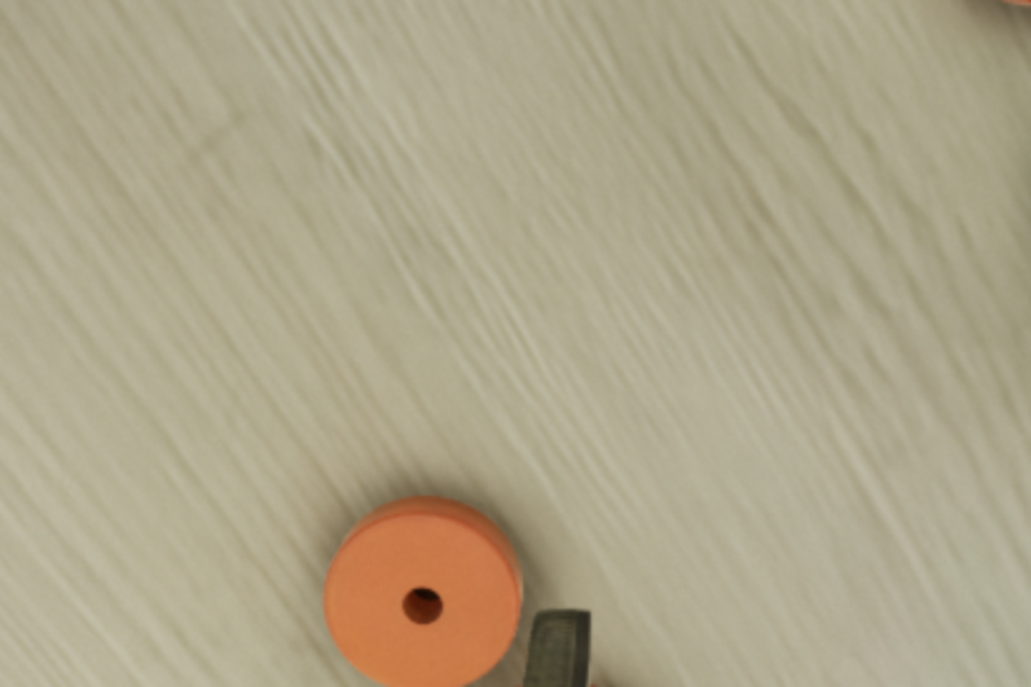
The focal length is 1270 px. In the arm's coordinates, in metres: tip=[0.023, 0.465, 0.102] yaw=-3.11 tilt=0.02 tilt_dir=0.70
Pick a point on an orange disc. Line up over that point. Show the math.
Orange disc: at (453, 554)
Spot straight below the gripper: (747, 494)
Gap right in the picture ≈ -0.053 m
Gap up in the picture ≈ -0.011 m
Picture right, in the arm's axes = (cos(yaw), sin(yaw)) = (cos(-3.11), sin(-3.11)) = (-1.000, -0.032)
Picture up, in the arm's axes = (-sin(yaw), cos(yaw)) = (0.032, -1.000)
Move = gap right × picture right + gap up × picture up = -0.053 × (-1.000, -0.032) + (-0.011) × (0.032, -1.000) = (0.053, 0.013) m
Goal = tip + move = (0.023, 0.465) + (0.053, 0.013) = (0.076, 0.478) m
Distance to move = √(0.053² + 0.013²) = 0.055 m
Lined up already (within 0.02 m)? 0.055 ≥ 0.02, so no
